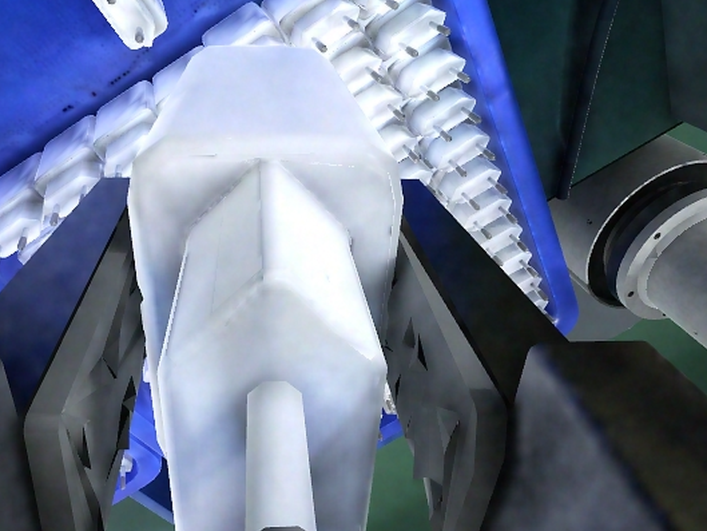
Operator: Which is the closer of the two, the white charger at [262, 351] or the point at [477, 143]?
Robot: The white charger at [262, 351].
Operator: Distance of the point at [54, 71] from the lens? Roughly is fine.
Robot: 32 cm.
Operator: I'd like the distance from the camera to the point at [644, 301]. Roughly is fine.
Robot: 55 cm.
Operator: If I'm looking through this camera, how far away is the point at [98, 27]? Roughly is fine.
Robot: 31 cm.
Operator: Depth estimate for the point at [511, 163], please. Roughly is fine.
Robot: 37 cm.
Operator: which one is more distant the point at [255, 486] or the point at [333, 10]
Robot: The point at [333, 10].
